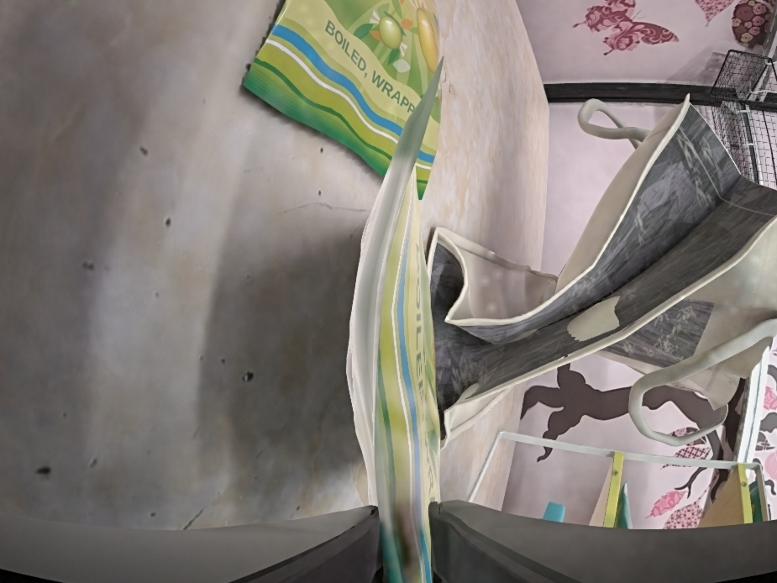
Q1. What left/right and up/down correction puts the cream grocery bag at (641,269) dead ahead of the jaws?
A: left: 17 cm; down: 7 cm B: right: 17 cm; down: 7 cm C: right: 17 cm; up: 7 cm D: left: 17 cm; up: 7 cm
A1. C: right: 17 cm; up: 7 cm

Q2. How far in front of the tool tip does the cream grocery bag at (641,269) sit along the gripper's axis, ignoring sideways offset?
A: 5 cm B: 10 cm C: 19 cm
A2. C: 19 cm

